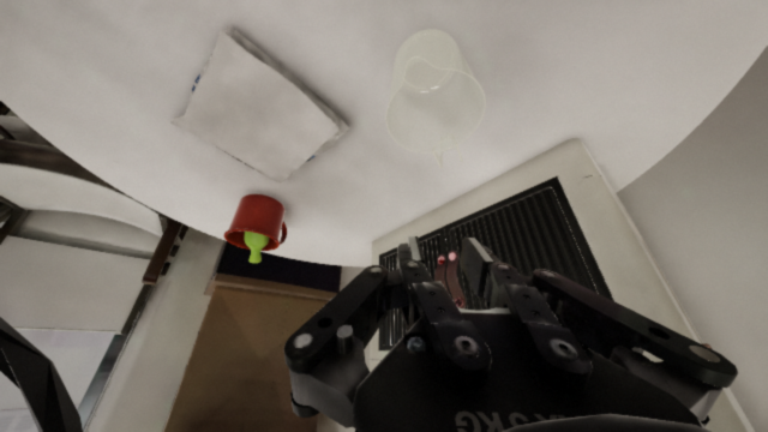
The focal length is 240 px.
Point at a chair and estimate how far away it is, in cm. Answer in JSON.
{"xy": [65, 301], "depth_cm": 91.7}
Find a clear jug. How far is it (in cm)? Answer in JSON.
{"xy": [433, 107], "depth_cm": 26.4}
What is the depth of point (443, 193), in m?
0.449
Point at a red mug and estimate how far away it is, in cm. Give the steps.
Position in the image: (268, 216)
Edges: (235, 212), (286, 236)
Apparent span = √((286 - 235)² + (236 - 212)²) = 56 px
Physical span ≈ 10.9 cm
Depth = focal length × physical span / apparent span = 240 × 10.9 / 56 = 46.7 cm
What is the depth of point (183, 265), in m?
1.201
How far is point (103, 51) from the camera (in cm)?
24.0
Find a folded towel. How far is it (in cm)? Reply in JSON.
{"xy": [286, 109], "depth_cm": 27.4}
